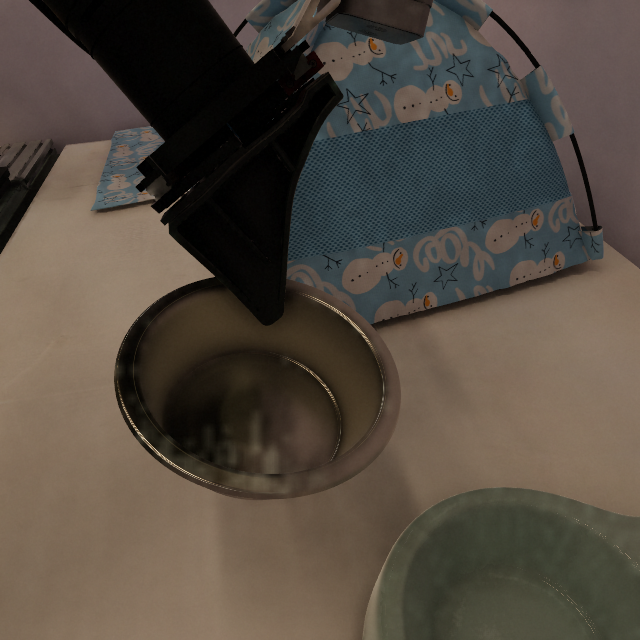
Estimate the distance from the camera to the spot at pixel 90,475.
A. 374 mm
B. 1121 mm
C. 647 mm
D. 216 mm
A
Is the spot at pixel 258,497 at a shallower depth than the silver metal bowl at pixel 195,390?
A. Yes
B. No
A
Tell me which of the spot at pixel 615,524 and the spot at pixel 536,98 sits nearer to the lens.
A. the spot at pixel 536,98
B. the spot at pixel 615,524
B
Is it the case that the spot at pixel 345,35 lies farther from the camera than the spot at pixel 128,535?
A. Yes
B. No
A
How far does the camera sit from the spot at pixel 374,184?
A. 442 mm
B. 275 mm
A
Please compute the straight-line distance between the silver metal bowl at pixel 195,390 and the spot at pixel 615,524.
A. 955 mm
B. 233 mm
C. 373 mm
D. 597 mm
B
